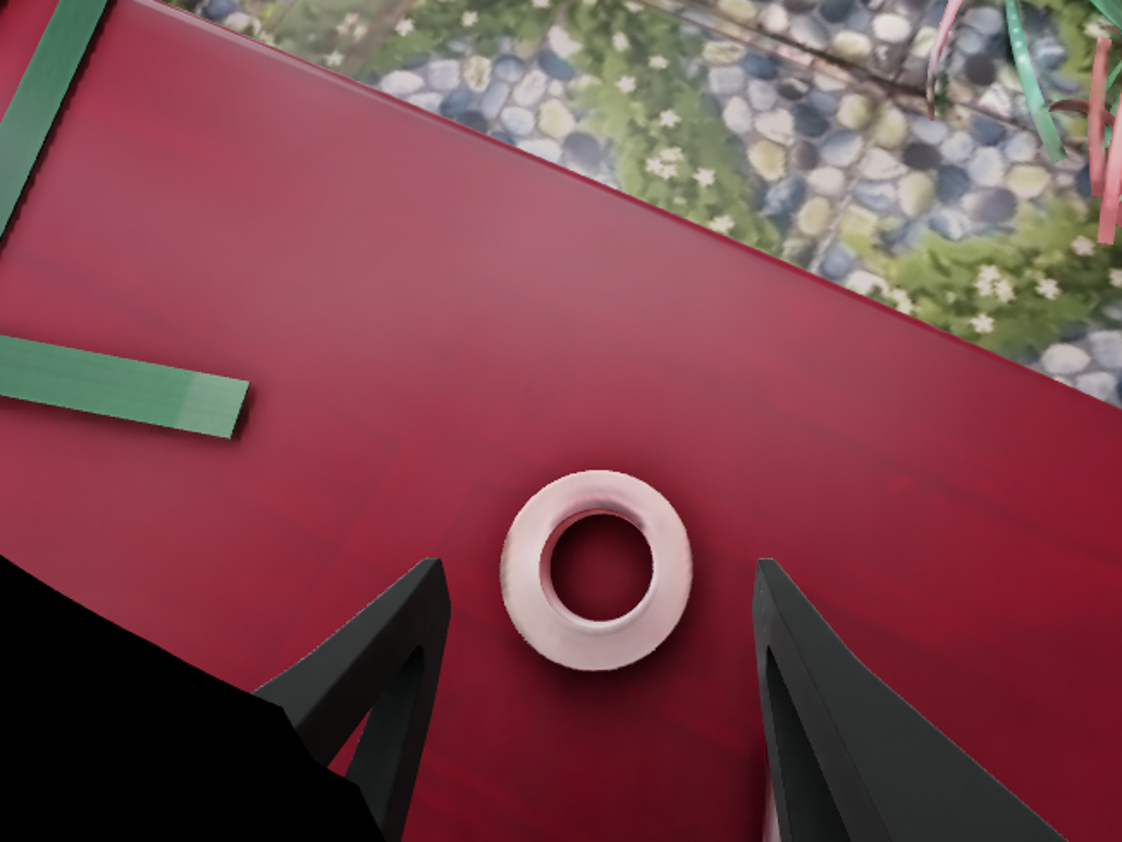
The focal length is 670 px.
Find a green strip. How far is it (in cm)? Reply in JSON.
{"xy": [197, 402], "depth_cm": 17.8}
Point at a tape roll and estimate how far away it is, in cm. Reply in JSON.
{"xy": [646, 625], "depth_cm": 15.0}
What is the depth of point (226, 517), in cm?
17.4
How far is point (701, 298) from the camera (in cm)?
19.2
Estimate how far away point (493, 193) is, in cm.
20.0
